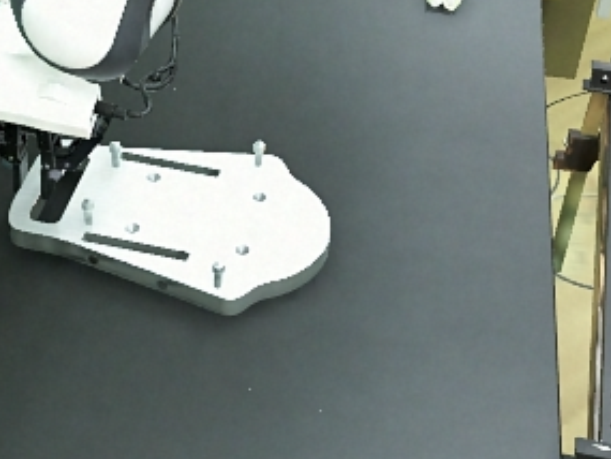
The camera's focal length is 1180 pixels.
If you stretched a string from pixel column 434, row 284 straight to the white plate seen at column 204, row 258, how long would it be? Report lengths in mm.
200 millimetres
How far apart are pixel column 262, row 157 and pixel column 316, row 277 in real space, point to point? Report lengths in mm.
143 millimetres
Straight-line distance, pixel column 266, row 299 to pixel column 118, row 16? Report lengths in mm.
330 millimetres
